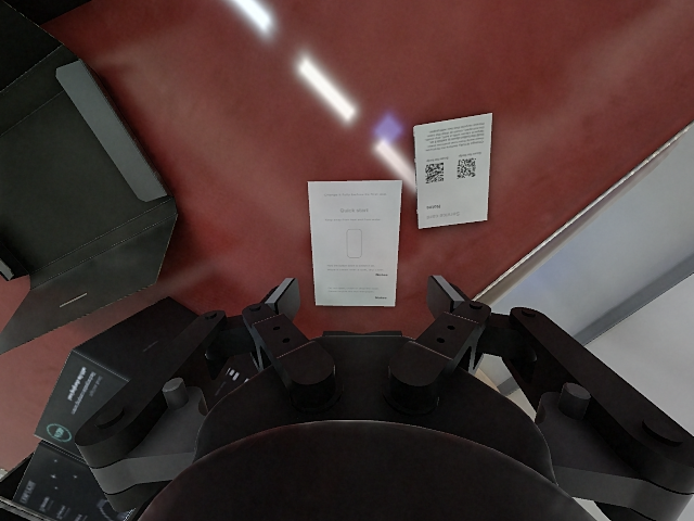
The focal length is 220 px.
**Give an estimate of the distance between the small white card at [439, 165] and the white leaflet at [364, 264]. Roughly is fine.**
0.09 m

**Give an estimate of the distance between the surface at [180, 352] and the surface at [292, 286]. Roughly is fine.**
0.07 m

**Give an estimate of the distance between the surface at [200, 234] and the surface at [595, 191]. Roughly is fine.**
0.31 m

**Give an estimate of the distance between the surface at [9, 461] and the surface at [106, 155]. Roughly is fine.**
0.46 m

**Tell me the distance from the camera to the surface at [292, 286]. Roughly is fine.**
0.14 m

